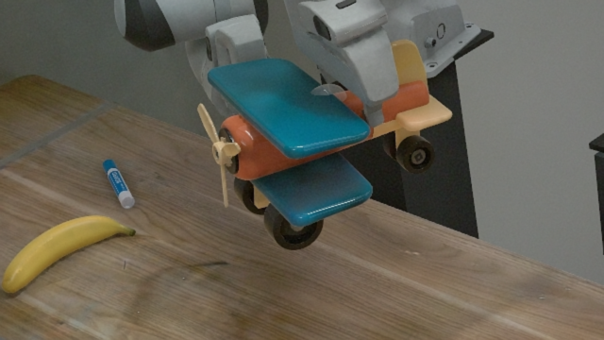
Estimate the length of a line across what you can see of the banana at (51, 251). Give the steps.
Physical span ≈ 16.2 cm
Endpoints: (3, 274), (116, 221)
Apparent span = √((116 − 3)² + (274 − 221)²) = 125 px
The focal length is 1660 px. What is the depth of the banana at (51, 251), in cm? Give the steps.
Distance from the camera = focal length × physical span / apparent span = 1660 × 16.2 / 125 = 215.1 cm
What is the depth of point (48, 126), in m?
2.428
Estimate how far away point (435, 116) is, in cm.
181.6
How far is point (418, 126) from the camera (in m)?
1.807
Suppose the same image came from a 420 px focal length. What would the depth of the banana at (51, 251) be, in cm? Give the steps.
Distance from the camera = focal length × physical span / apparent span = 420 × 16.2 / 125 = 54.4 cm
